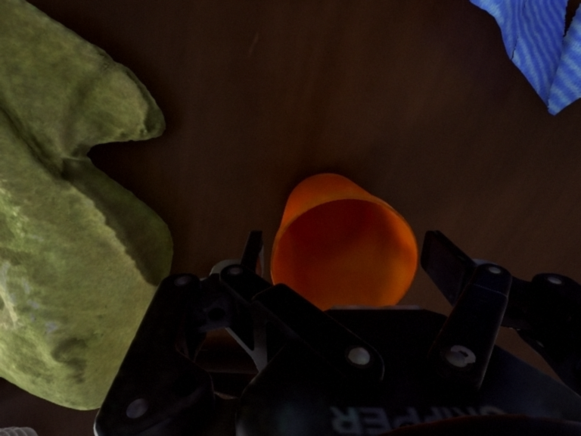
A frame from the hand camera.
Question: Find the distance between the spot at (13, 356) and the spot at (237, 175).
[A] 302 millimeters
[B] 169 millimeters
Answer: [B] 169 millimeters

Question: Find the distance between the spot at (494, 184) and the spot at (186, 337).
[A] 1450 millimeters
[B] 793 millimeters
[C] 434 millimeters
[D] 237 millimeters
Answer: [D] 237 millimeters

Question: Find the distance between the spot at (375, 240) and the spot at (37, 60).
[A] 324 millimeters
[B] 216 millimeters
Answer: [B] 216 millimeters

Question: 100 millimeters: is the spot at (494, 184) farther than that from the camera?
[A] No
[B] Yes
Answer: [B] Yes

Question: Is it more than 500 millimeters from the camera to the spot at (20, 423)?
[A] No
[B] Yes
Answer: [A] No

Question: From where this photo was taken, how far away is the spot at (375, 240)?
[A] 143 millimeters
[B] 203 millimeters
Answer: [B] 203 millimeters

